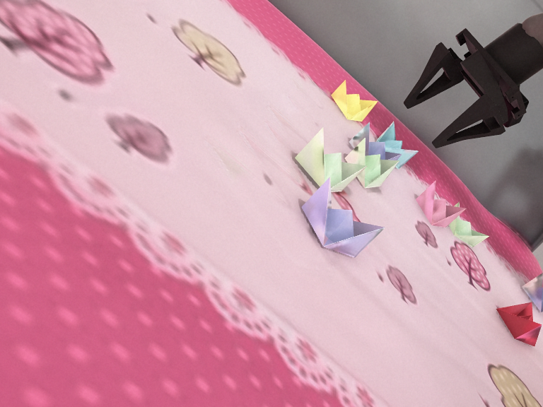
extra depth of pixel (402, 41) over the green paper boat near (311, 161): 33.5 centimetres
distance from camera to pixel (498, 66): 53.3 centimetres
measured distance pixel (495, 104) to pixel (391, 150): 12.5 centimetres
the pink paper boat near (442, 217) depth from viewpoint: 57.9 centimetres
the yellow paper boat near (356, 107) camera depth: 61.5 centimetres
